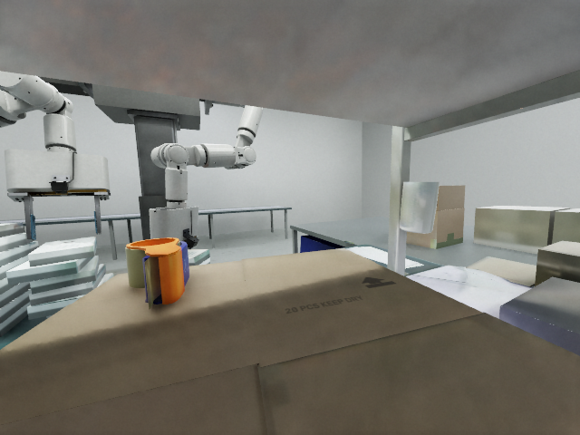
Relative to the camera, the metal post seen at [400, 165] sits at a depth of 53.8cm.
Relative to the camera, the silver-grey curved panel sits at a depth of 49.2cm.
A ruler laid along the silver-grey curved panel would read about 12.0cm.
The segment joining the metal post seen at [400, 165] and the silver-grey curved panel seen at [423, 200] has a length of 10.9cm.
